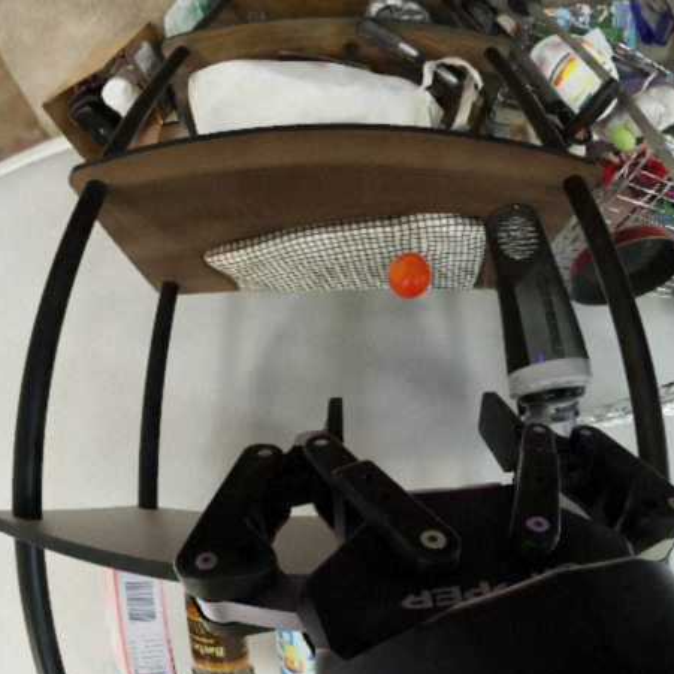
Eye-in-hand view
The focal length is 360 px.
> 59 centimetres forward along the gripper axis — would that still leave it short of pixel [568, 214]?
no
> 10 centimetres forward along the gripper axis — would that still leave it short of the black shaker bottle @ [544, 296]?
yes
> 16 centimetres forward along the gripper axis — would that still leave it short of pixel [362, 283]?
yes
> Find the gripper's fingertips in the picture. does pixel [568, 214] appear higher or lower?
higher
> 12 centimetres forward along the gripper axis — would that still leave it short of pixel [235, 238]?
yes
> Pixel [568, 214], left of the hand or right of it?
right
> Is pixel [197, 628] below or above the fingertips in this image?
below
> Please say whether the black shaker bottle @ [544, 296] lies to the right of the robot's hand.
yes
